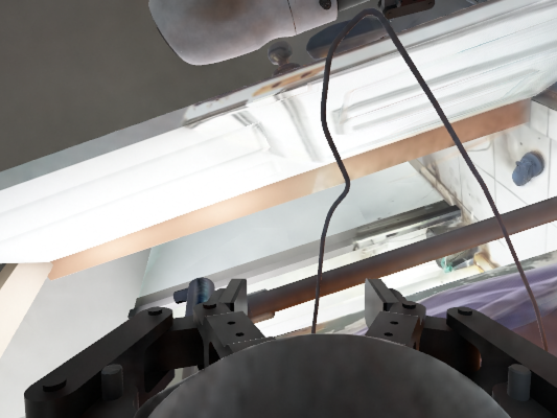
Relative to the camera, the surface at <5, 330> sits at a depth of one thousand three hundred twelve millimetres.
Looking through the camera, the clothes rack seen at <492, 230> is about two hundred ninety-one millimetres away.
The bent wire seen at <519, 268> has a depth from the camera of two hundred twenty-four millimetres.
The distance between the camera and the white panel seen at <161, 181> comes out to one thousand sixty-eight millimetres.
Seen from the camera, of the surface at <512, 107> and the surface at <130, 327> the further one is the surface at <512, 107>.
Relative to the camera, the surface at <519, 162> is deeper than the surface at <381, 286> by one thousand four hundred sixty-one millimetres.
